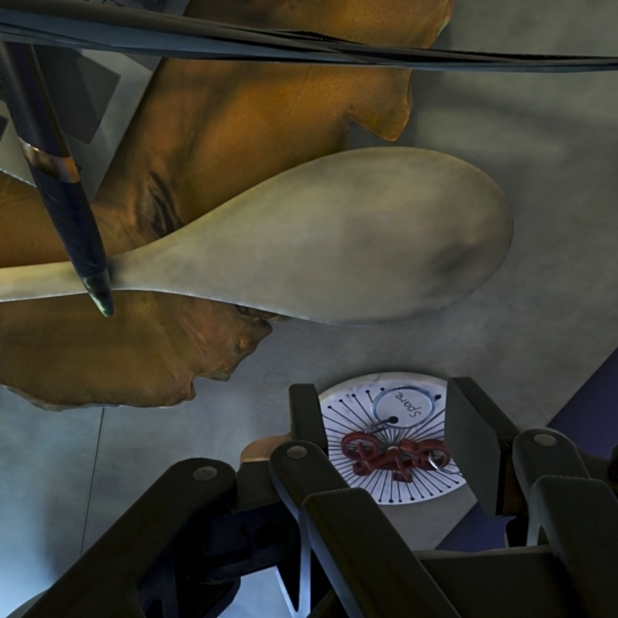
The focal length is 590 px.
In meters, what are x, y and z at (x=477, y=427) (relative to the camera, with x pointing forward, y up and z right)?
(0.144, -0.029, 0.041)

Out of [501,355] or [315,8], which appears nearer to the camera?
[315,8]

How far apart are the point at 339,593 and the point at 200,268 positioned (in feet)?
0.40

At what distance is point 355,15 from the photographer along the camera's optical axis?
0.508ft

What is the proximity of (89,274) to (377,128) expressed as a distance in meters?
0.09

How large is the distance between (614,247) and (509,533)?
0.507 feet

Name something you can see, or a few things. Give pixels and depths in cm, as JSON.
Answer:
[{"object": "wooden spoon", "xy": [372, 271], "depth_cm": 18.9}, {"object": "round white tag", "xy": [404, 398], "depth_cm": 28.5}, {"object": "dark pen", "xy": [41, 137], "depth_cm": 15.5}]

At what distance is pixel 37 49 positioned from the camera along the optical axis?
0.17 meters

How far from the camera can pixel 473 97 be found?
0.20 metres

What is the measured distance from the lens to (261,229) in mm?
179

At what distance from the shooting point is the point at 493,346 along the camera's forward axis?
10.83 inches

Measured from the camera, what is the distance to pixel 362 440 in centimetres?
30.8

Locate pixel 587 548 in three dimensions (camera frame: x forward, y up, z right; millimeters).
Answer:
(84, -34, 40)

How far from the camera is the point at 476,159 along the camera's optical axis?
0.22 meters

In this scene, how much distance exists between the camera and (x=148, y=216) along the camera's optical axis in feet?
0.66

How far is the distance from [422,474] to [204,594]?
23.0cm

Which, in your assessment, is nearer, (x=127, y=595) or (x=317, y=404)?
(x=127, y=595)

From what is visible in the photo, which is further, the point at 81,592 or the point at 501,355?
the point at 501,355
